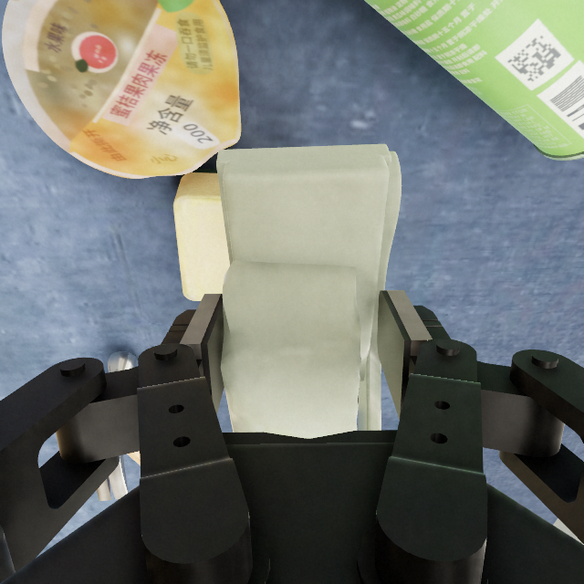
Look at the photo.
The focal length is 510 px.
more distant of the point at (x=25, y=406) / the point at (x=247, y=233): The point at (x=247, y=233).
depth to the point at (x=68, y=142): 23.6 cm.
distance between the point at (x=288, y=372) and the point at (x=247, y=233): 3.9 cm.
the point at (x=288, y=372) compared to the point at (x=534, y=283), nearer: The point at (x=288, y=372).
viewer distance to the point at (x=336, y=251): 14.1 cm.
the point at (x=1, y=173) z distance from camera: 28.6 cm.
